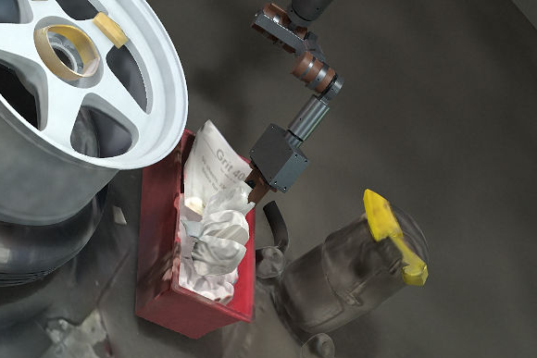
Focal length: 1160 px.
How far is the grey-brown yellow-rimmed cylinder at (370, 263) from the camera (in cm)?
267.9
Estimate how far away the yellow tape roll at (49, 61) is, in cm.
204.0
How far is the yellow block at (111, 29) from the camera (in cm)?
208.8
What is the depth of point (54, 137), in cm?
191.9
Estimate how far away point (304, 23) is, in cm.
253.2
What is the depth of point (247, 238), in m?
2.348
